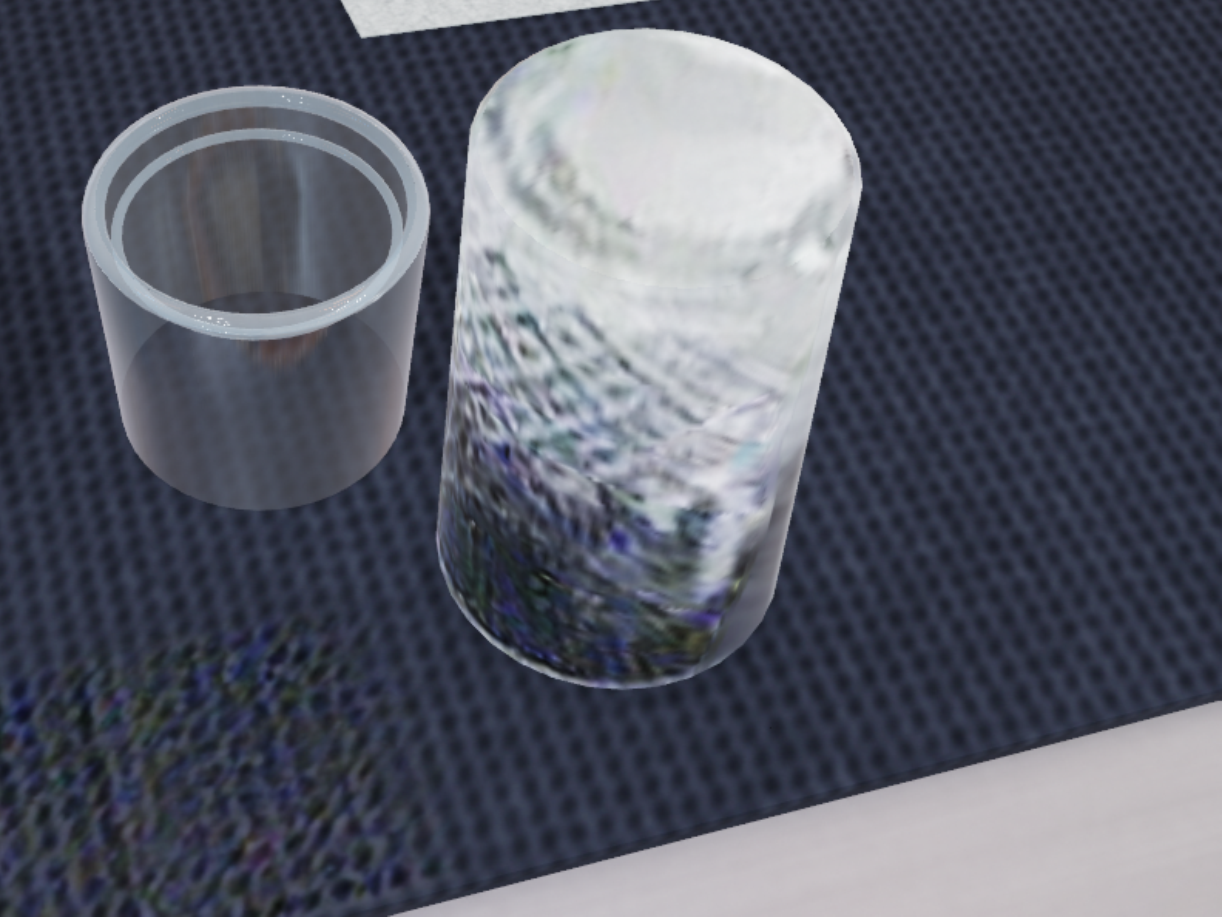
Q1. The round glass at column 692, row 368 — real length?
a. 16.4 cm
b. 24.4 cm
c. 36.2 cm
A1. a. 16.4 cm

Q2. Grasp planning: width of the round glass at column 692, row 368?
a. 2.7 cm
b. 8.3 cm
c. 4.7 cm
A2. b. 8.3 cm

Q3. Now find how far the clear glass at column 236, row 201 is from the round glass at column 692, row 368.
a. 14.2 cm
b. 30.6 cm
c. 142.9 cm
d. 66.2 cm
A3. a. 14.2 cm

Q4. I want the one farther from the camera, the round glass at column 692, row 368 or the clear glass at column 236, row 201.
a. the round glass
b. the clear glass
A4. b. the clear glass

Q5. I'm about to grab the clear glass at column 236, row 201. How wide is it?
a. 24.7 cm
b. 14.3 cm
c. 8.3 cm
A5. c. 8.3 cm

